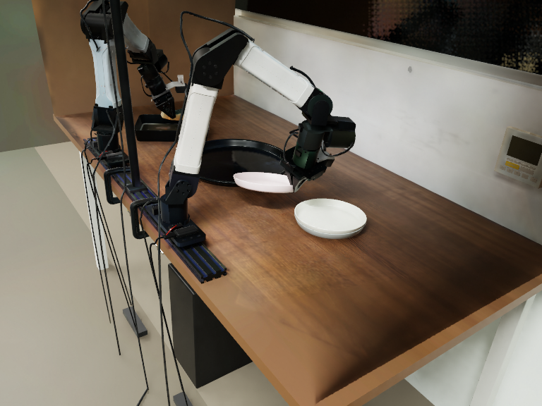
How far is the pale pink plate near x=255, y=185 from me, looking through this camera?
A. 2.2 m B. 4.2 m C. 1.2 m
C
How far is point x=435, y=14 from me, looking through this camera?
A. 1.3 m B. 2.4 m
A
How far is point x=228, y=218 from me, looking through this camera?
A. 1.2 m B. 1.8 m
A
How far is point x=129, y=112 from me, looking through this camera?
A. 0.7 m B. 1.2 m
B
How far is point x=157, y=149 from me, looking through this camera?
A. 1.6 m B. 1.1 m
A
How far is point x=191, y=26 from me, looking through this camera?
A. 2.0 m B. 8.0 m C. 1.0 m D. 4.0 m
A
